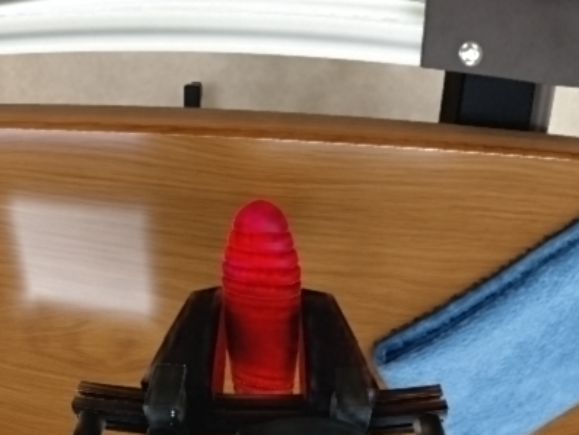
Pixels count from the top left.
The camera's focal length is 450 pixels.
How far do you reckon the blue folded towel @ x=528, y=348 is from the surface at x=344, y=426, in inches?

About 7 in

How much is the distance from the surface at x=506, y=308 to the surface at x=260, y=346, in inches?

About 5 in

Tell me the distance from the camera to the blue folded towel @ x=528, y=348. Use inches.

About 9 in

